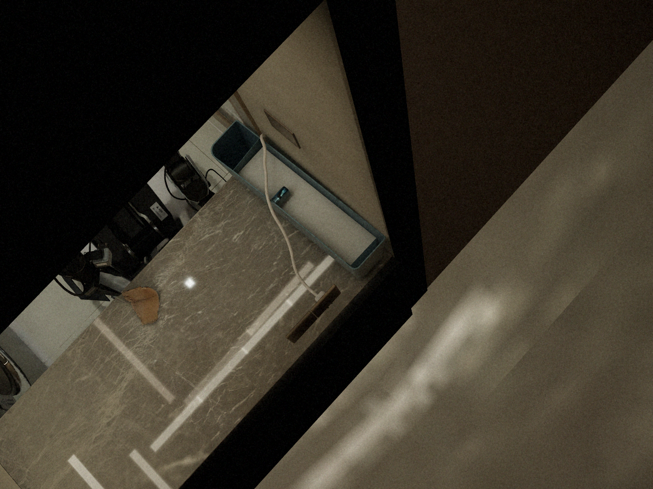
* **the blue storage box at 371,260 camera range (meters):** 1.96
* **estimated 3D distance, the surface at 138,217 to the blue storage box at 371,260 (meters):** 1.19
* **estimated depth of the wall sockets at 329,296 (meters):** 1.85
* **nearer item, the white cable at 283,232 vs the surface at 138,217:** white cable at 283,232
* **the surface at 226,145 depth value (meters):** 2.08
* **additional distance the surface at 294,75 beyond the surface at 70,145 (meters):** 0.57
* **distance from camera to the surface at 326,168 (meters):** 1.75
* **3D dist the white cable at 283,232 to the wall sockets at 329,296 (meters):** 0.22
